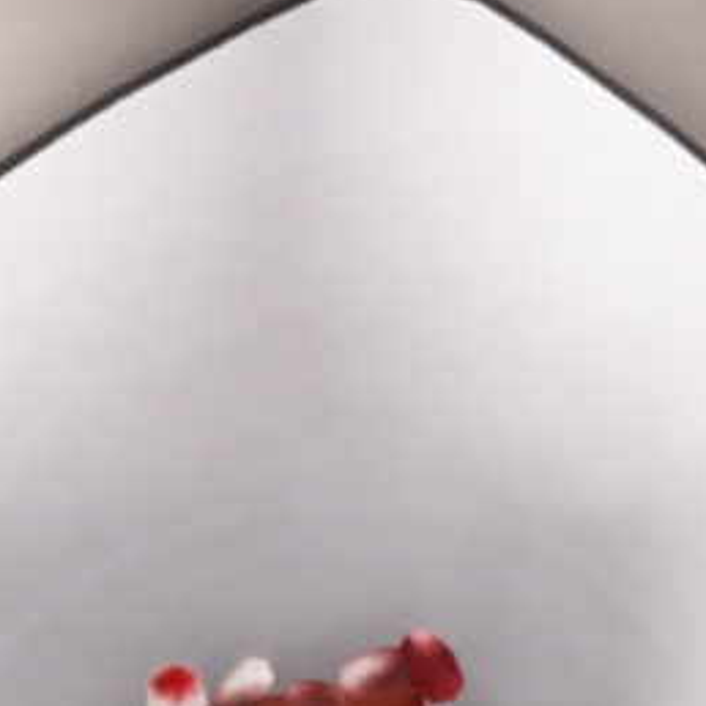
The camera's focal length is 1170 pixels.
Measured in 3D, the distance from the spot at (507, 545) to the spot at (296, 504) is 2.6 cm.
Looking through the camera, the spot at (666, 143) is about 11.9 cm away.
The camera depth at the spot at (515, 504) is 13.7 cm.
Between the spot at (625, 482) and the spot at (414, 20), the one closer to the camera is the spot at (414, 20).
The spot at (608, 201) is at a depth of 12.3 cm.
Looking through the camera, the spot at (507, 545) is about 13.8 cm away.
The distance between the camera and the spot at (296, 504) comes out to 13.6 cm.
